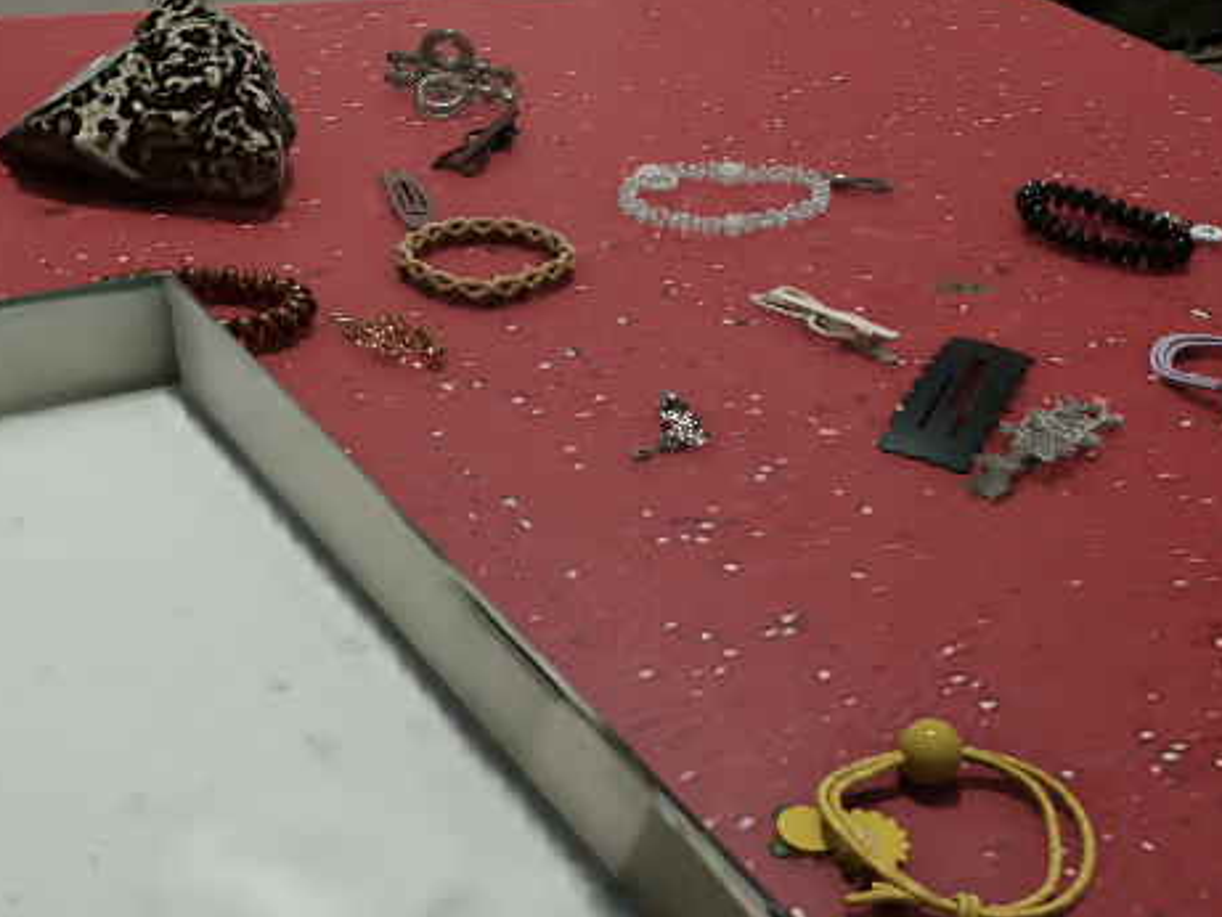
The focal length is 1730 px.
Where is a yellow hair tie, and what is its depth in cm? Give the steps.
Position in the image: (934, 740)
Edge pixels: (824, 779), (1071, 903)
Apparent size = sqrt((1071 - 824)^2 + (903 - 779)^2) = 276 px
Physical size ≈ 5.2 cm
Depth = focal length * physical size / apparent size = 1730 * 5.2 / 276 = 32.6 cm
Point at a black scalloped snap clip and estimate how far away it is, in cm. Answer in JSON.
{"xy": [1000, 375], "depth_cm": 51.8}
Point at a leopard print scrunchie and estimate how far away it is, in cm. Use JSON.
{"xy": [200, 136], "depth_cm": 57.3}
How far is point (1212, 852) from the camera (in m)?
0.351
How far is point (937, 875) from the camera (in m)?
0.338
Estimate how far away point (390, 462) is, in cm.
45.4
